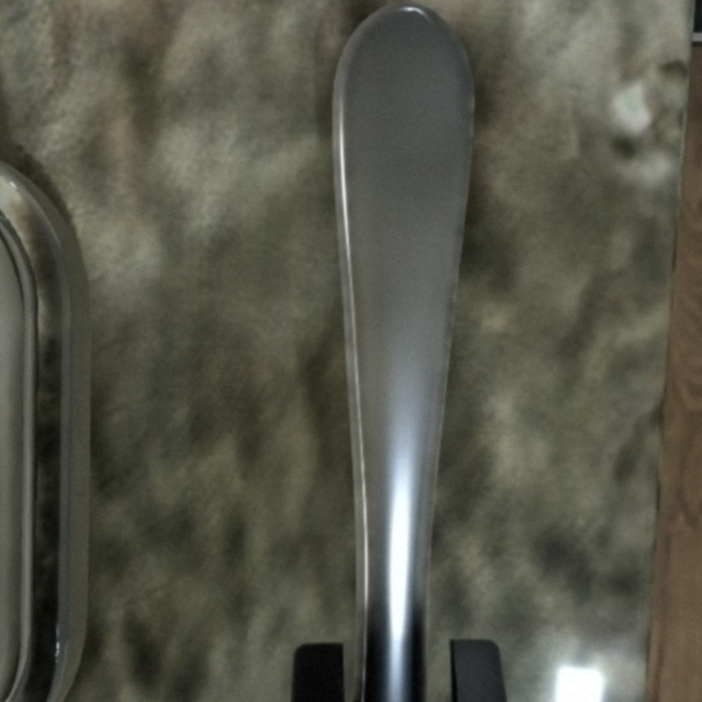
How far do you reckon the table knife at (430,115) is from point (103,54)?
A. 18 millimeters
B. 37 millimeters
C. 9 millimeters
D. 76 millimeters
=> D
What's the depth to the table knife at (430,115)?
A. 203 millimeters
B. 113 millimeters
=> B
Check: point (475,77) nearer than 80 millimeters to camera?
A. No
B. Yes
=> A
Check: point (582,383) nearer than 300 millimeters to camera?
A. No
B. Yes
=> B
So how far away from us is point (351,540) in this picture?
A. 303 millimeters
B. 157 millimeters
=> B
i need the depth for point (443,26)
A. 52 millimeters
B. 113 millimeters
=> B
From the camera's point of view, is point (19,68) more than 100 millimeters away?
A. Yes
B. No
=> A
